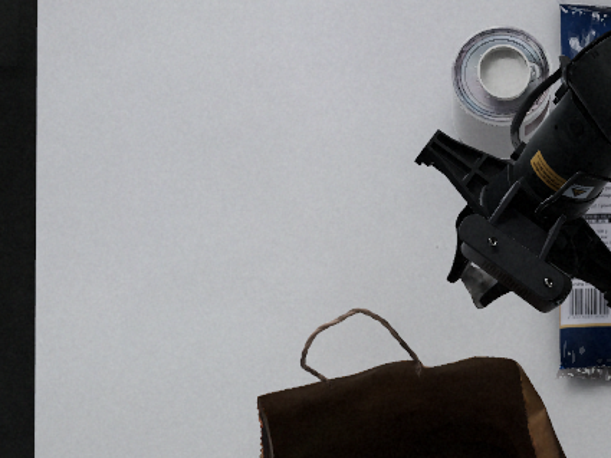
The point at (5, 6) is how far from the camera? Estimated at 3.57 m.
Looking at this photo, what's the depth of the point at (478, 412)? Close to 2.67 m.
How far off is the point at (421, 188) from whoever took this picture? 2.78 m or so.
I want to know how far the point at (365, 262) is from the camera. 2.77 m, roughly.
